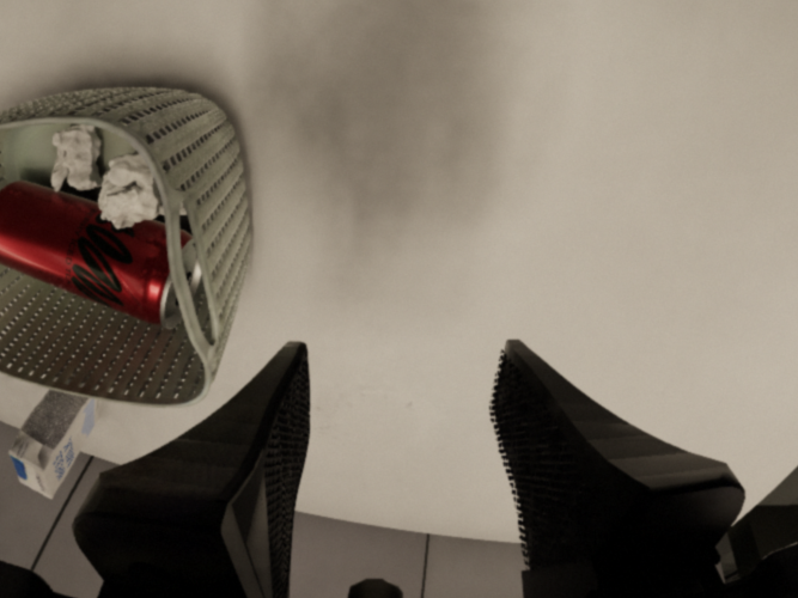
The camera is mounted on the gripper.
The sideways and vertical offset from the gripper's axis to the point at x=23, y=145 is 0.240 meters left and 0.069 meters up.
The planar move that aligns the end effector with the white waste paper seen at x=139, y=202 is 0.117 meters left and 0.030 meters up.
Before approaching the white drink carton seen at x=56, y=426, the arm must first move 0.273 meters left and 0.151 meters down.
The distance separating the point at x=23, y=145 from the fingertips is 0.295 meters.
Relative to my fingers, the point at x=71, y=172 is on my left.
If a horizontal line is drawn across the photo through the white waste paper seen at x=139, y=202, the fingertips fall below it.
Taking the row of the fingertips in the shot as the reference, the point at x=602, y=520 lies below it.
